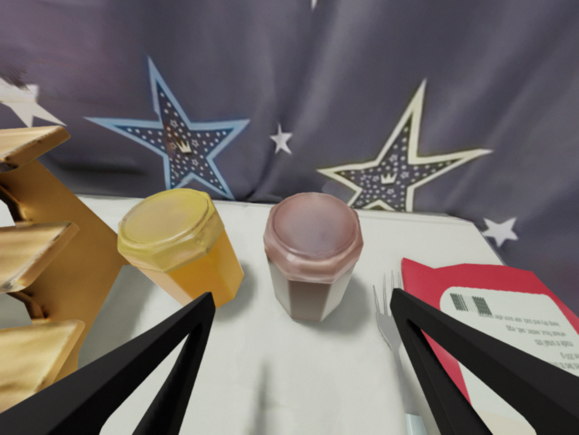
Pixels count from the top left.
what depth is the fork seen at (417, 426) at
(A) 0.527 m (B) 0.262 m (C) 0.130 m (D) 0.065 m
C
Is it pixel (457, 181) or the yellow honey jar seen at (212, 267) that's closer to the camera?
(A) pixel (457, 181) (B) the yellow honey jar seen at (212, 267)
B
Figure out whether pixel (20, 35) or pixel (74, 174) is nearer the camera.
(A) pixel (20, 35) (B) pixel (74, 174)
A
